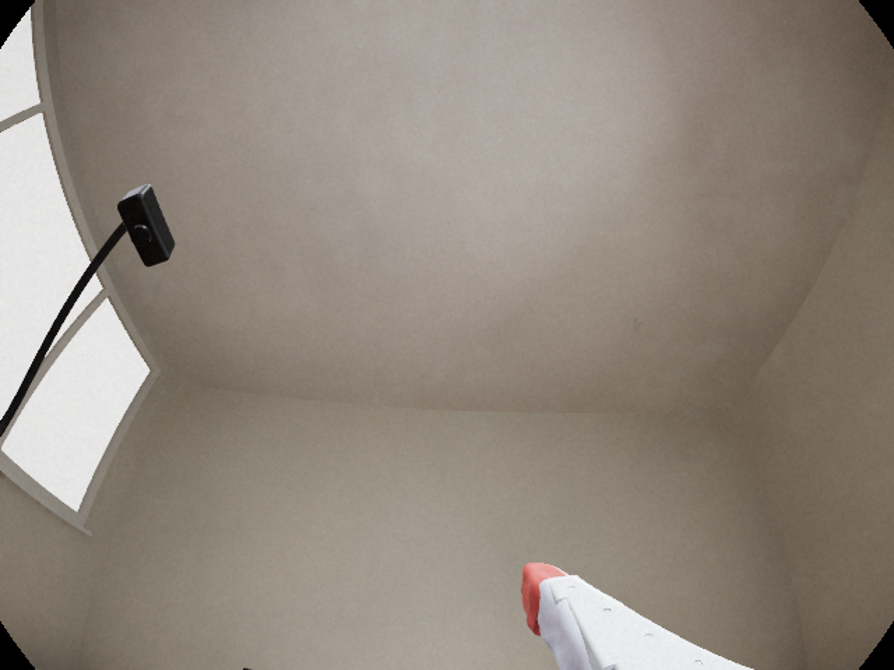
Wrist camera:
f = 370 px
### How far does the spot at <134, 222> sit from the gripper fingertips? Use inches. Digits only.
13.2

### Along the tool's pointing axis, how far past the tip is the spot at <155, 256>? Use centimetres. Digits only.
16.9

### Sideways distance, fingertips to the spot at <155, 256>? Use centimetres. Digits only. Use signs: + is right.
-25.8

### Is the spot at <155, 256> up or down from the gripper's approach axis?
up

